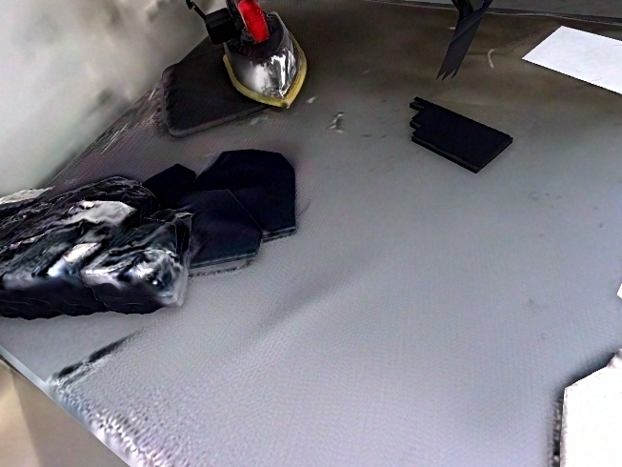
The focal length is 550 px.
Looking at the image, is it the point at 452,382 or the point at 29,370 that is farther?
the point at 29,370

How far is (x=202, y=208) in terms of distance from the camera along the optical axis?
65.1 centimetres

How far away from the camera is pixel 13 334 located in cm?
61.2

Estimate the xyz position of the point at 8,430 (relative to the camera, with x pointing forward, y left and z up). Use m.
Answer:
(0.636, 0.361, -0.234)

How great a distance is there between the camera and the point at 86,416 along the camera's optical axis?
528 millimetres

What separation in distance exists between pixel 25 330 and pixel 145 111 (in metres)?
0.385

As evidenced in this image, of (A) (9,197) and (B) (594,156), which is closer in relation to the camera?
(B) (594,156)

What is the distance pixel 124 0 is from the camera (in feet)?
2.828

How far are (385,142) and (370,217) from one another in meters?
0.120

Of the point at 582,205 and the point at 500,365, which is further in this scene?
the point at 582,205

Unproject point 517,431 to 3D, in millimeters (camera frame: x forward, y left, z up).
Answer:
(438, -158, -152)

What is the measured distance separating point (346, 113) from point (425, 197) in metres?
0.186

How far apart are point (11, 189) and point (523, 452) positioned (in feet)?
2.489

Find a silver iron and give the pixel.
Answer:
(269, 59)

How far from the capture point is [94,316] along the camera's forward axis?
0.601 metres

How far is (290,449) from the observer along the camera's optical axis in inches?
18.30

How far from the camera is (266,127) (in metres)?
0.745

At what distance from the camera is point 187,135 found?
0.771 m
